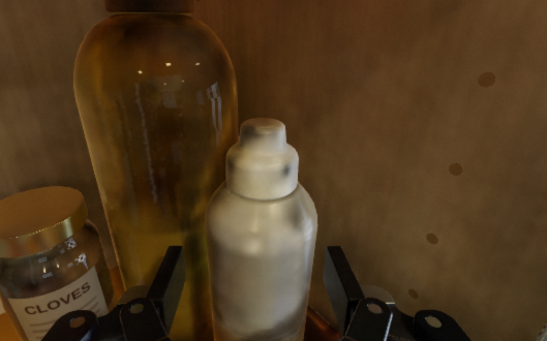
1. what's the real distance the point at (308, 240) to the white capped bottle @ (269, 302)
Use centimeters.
4 cm
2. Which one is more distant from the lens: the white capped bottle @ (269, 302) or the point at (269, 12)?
The point at (269, 12)
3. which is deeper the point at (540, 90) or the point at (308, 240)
The point at (308, 240)
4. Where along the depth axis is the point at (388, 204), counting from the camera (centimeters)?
14 cm
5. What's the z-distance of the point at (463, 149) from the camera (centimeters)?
11 cm
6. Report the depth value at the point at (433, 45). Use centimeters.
11 cm
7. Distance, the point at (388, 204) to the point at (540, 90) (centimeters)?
7 cm
